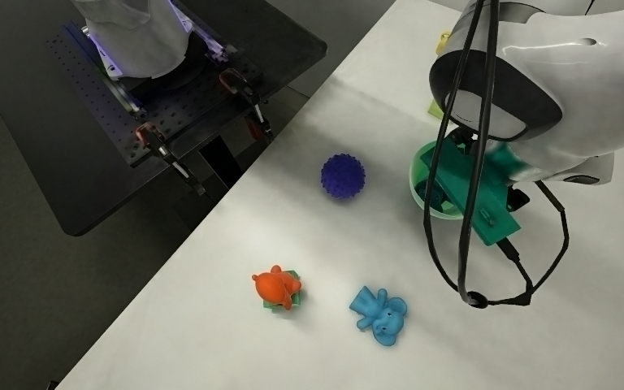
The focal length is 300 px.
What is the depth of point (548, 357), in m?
0.462
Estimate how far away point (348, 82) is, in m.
0.713
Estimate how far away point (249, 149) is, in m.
1.305
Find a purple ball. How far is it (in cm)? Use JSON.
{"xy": [347, 170], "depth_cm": 52.6}
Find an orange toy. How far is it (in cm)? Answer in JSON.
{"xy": [277, 288], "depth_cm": 41.1}
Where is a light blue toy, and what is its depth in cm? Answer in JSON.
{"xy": [374, 309], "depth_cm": 48.3}
